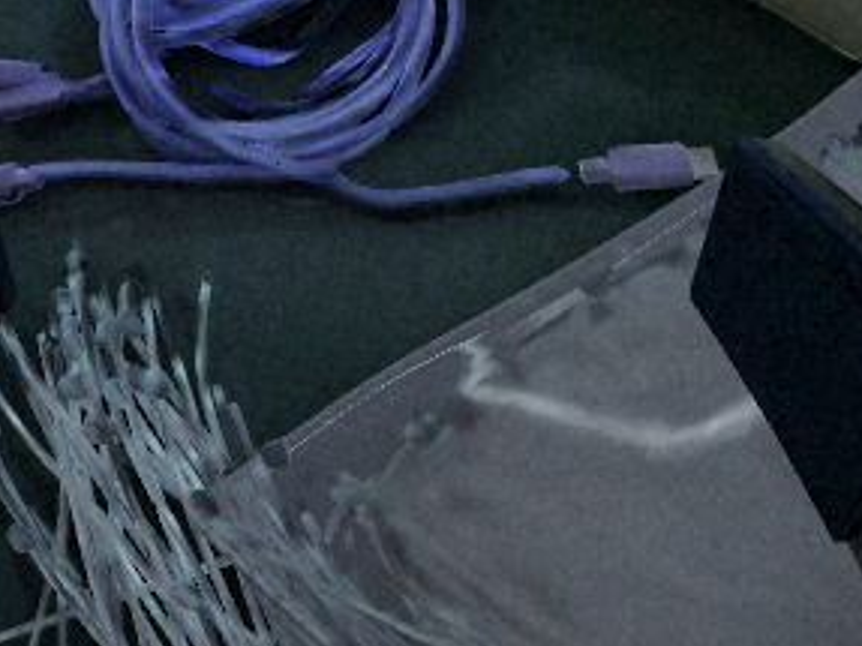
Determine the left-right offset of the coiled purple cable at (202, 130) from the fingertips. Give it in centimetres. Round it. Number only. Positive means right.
-3

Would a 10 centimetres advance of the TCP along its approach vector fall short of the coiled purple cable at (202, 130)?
No

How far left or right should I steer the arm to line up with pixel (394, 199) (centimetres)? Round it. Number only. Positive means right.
1

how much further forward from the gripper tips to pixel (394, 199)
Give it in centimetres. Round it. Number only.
6

